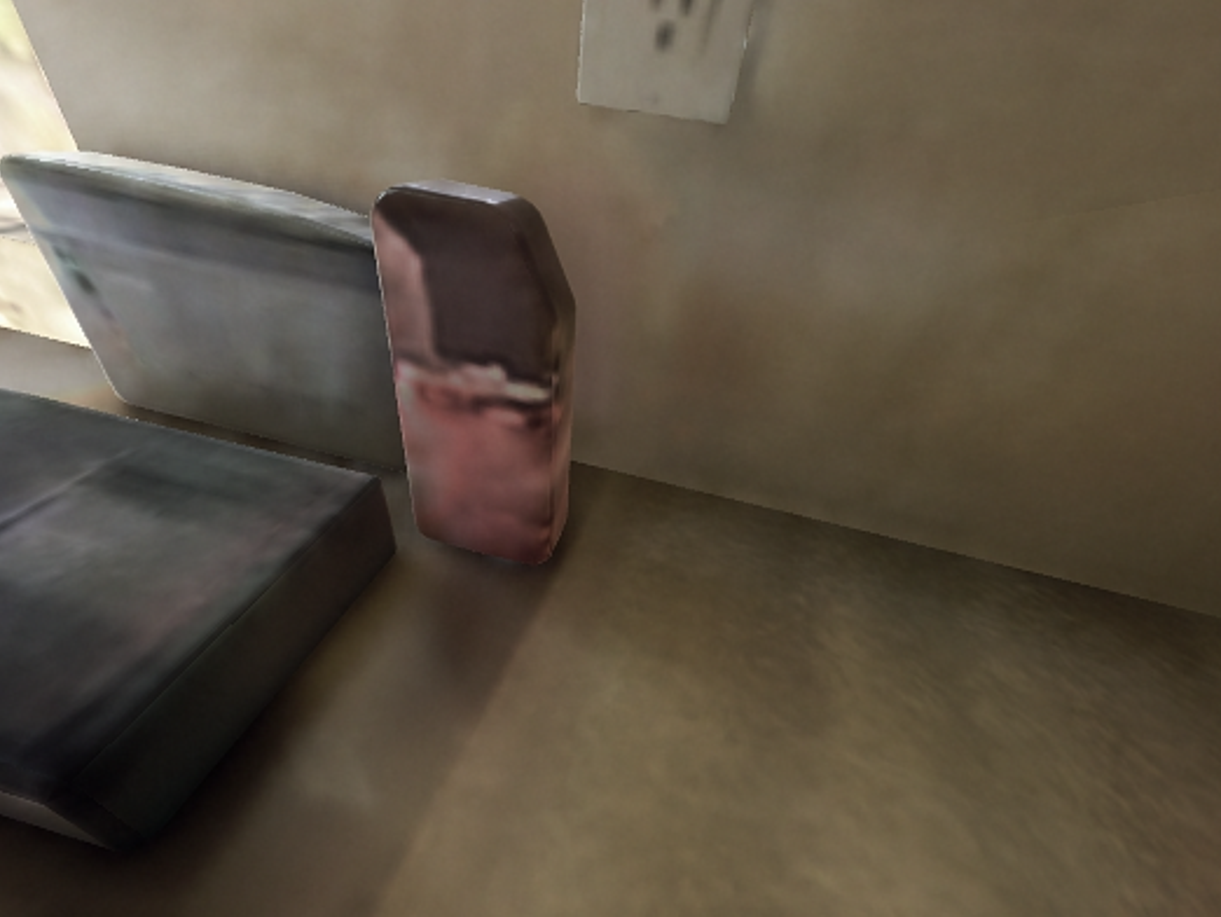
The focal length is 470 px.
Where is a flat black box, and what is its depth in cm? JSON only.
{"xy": [129, 684], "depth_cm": 13.4}
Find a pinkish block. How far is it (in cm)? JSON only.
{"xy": [492, 323], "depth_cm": 17.3}
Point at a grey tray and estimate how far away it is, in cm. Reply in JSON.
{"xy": [300, 314], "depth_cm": 23.9}
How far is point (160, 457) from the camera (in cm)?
20.5
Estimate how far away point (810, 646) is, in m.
0.231
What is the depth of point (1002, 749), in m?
0.204
